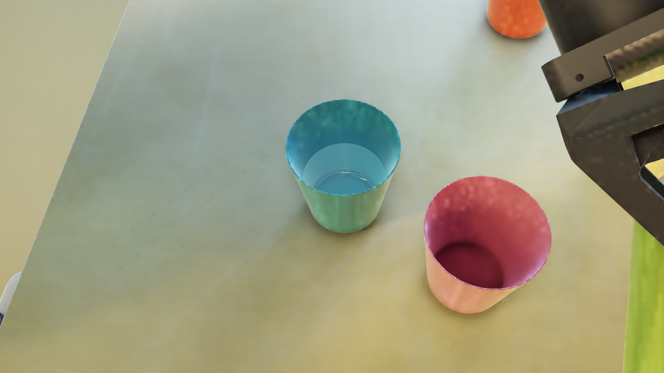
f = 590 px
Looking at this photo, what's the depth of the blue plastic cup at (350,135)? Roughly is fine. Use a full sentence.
The blue plastic cup at (350,135) appears at a camera distance of 43cm.

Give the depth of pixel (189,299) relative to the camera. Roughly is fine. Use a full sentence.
From the viewpoint of this photo, pixel (189,299) is 43cm away.

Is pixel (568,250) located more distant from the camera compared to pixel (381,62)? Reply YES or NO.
NO

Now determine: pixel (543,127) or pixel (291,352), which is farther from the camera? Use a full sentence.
Checking pixel (543,127) against pixel (291,352), the farther from the camera turns out to be pixel (543,127).

